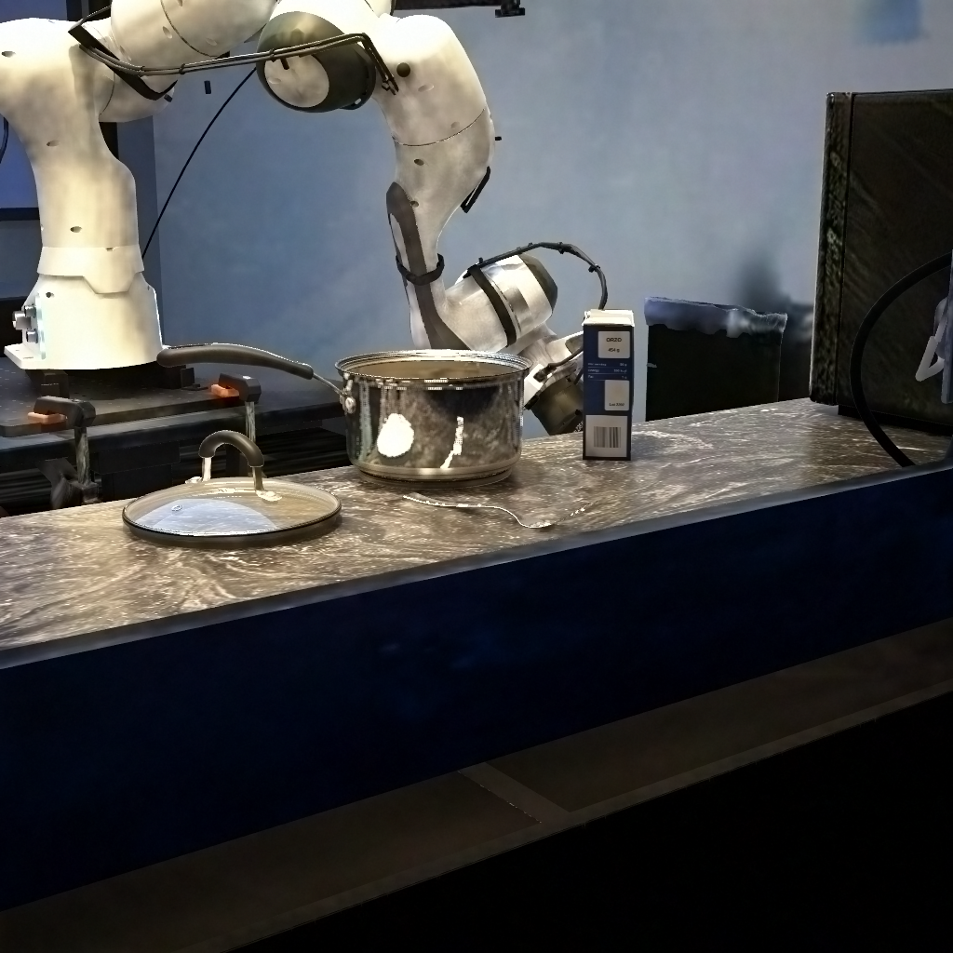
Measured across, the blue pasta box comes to 47 millimetres.
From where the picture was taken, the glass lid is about 1034 millimetres away.
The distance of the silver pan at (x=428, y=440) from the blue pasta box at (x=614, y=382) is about 212 millimetres.
